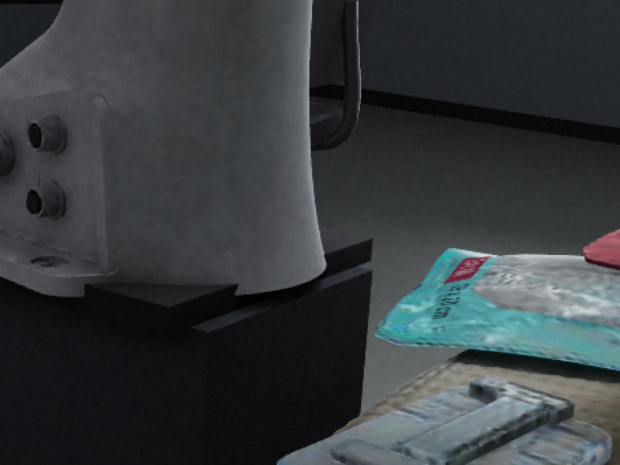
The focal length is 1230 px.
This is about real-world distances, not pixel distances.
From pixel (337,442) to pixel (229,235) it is 183 mm.
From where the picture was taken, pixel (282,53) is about 561 mm away.
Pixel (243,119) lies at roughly 553 mm from the camera.
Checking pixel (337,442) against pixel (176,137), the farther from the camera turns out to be pixel (176,137).
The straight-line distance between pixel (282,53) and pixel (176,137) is 63 mm.
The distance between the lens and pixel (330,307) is 612 mm.
